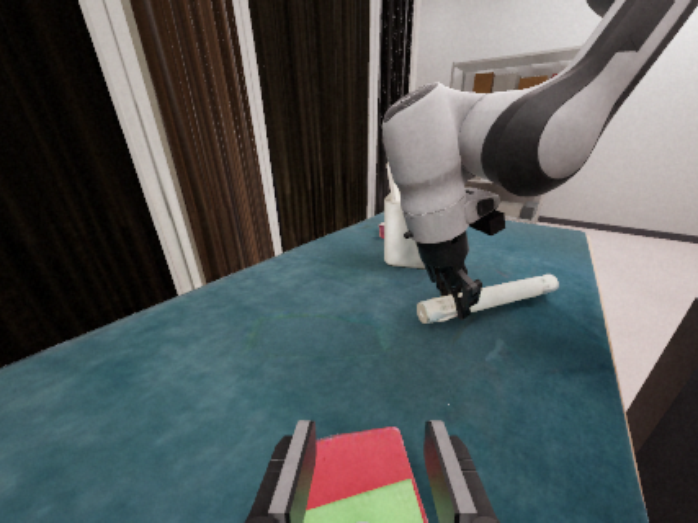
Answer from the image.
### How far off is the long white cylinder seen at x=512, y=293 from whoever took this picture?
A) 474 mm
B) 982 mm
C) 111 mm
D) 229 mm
A) 474 mm

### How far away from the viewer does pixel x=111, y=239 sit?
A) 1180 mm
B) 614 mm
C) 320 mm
B) 614 mm

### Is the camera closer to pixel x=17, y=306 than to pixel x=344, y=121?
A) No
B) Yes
B) Yes

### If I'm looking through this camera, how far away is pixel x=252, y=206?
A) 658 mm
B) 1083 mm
B) 1083 mm

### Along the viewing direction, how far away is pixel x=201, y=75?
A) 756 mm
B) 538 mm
A) 756 mm

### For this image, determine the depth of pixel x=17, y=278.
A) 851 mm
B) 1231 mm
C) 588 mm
C) 588 mm

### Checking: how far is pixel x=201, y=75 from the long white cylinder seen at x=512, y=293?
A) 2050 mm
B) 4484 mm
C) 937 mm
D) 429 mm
C) 937 mm

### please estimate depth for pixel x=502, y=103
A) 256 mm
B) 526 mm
A) 256 mm

